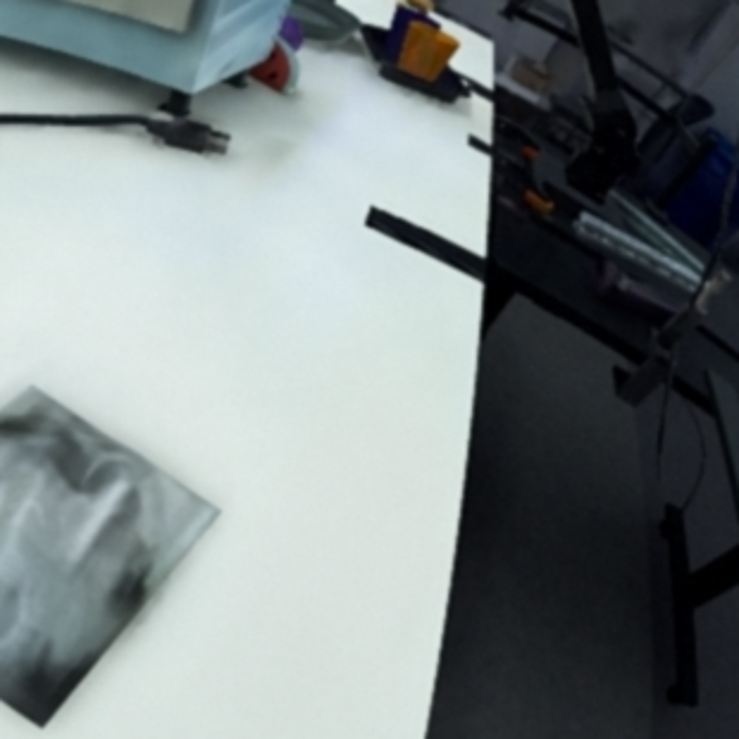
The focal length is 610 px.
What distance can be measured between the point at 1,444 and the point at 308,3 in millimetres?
970

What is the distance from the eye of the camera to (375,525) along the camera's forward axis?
0.295 meters

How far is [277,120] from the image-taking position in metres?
0.569

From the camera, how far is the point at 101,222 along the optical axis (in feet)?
1.203

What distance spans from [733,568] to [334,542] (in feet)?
4.659

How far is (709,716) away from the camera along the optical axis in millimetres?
1282

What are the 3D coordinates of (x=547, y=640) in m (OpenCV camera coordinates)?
(0.413, 0.596, 1.237)

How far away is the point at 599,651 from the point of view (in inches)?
50.21

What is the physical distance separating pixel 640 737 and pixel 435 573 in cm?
130.0

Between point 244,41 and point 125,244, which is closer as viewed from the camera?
point 125,244

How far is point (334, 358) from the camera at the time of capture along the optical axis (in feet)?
1.197

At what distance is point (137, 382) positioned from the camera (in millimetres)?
294

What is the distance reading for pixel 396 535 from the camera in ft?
0.973

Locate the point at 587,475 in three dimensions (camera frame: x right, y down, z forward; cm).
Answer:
(64.2, 29.2, 168.6)

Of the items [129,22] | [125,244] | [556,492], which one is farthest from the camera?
[556,492]

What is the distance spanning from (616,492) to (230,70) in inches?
62.74

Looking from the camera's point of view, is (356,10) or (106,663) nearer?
(106,663)

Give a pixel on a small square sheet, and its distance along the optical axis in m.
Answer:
[5, 570], 0.190 m

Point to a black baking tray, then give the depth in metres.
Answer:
[437,91], 0.816 metres

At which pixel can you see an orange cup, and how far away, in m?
(420,48), 0.788 m
